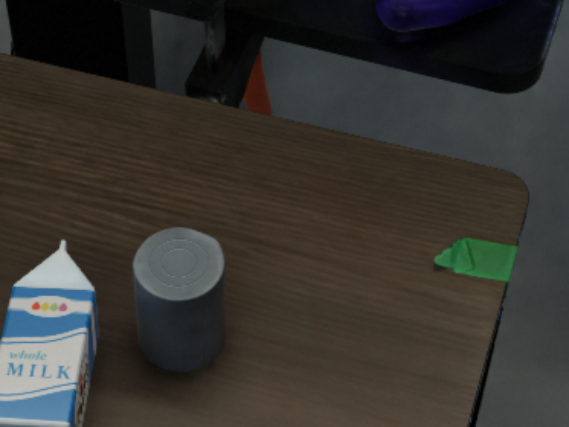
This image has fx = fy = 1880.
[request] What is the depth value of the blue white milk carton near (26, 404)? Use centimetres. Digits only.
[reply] 86.0
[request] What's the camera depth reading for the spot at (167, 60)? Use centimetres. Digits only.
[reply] 199.0
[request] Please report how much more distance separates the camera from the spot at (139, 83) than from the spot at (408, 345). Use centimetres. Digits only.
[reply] 34.0
